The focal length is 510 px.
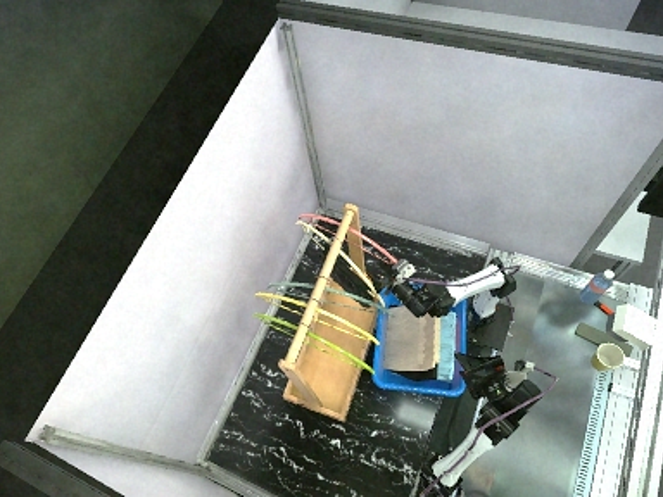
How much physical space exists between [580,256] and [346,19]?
1238mm

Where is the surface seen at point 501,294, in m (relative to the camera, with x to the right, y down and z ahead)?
(0.516, 0.140, 1.584)

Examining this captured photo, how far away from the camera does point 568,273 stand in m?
2.015

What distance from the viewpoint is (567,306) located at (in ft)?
6.425

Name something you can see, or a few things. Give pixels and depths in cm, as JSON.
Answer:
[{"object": "yellow cup", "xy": [606, 361], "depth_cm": 184.8}, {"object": "water bottle", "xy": [596, 283], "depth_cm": 182.1}]

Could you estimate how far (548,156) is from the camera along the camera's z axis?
1572mm

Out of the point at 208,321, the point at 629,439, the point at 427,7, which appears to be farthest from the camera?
the point at 427,7

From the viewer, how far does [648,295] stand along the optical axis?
1.942 meters

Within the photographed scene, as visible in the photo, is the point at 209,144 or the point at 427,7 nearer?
the point at 209,144

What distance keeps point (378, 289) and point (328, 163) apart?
0.740m

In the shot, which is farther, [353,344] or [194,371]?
[353,344]

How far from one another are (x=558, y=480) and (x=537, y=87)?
1.237m

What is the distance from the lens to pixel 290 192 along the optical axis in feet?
6.518

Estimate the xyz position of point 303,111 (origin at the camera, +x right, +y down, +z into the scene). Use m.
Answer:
(-0.101, -0.477, 1.755)

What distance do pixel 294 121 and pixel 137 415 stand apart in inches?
43.23

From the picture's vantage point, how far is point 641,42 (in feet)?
8.293

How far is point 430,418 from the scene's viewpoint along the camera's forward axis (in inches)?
71.68

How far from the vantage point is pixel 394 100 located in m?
1.607
